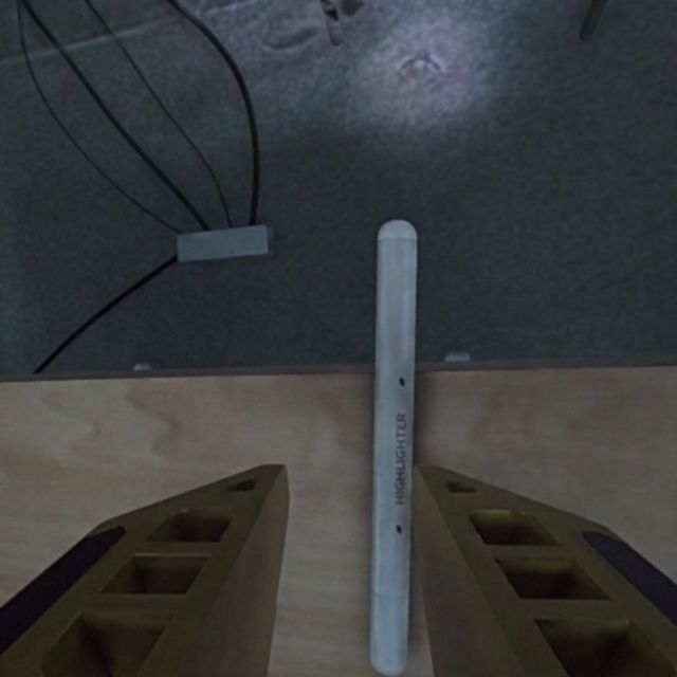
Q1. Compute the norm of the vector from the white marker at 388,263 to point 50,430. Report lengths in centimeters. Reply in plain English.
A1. Around 15.7 cm.

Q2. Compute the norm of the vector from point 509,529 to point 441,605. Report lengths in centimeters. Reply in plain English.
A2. Around 1.7 cm.

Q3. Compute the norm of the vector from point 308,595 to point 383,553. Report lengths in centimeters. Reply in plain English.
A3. Around 4.2 cm.

